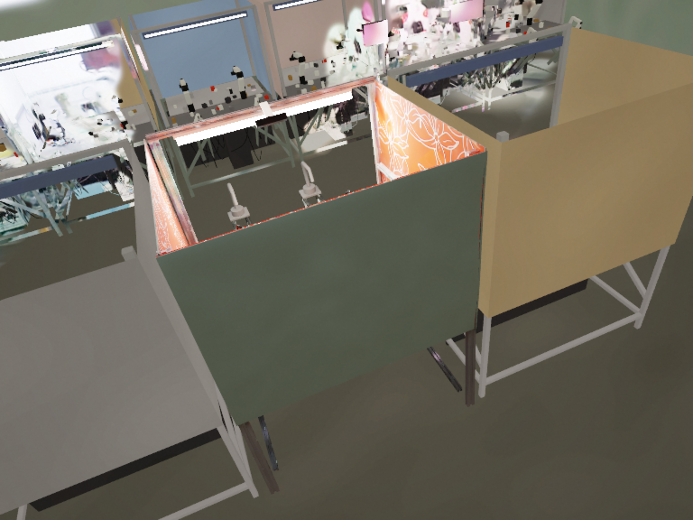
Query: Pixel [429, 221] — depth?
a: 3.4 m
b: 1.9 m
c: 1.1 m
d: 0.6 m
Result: b
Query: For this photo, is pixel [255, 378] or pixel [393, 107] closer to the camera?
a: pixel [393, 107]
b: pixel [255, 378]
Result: b
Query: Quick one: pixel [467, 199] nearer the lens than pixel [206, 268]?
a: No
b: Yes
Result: a
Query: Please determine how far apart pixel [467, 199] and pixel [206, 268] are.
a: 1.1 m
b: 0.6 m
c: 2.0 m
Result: a
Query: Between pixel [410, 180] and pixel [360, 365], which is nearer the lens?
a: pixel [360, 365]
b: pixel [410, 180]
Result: b
